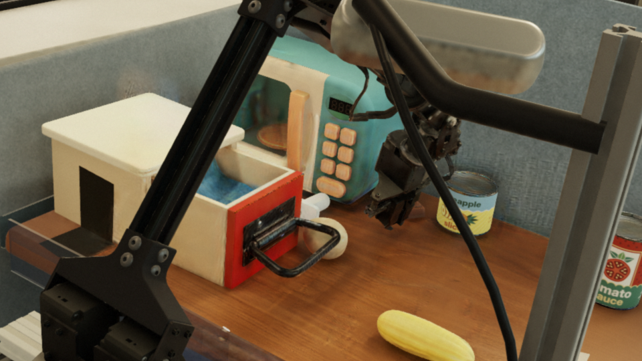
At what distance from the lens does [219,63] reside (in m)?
0.507

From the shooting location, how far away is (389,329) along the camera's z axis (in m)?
0.698

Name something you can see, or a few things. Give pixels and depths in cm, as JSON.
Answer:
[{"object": "drawer", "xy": [242, 239], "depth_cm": 75.1}, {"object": "yellow vegetable", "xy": [457, 355], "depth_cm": 67.1}]

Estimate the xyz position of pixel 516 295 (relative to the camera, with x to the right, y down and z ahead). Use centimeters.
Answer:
(19.8, 11.6, 80.6)

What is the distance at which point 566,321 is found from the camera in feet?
0.965

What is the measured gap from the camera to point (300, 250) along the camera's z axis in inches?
33.18

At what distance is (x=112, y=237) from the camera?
2.680ft

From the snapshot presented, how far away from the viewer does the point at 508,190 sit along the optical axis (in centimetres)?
93.8

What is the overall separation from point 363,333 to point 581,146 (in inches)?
18.99

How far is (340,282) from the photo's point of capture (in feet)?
2.609

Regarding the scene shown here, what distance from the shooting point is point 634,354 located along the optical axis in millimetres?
734

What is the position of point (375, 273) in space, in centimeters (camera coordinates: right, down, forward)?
(5.5, 9.5, 81.6)

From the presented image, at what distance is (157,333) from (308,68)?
49.9 cm

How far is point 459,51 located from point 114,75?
2.350ft

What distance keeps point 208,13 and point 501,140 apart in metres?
0.449

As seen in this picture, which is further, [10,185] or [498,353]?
[10,185]

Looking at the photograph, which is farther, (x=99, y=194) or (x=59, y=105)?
(x=59, y=105)

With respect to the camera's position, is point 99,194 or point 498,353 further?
point 99,194
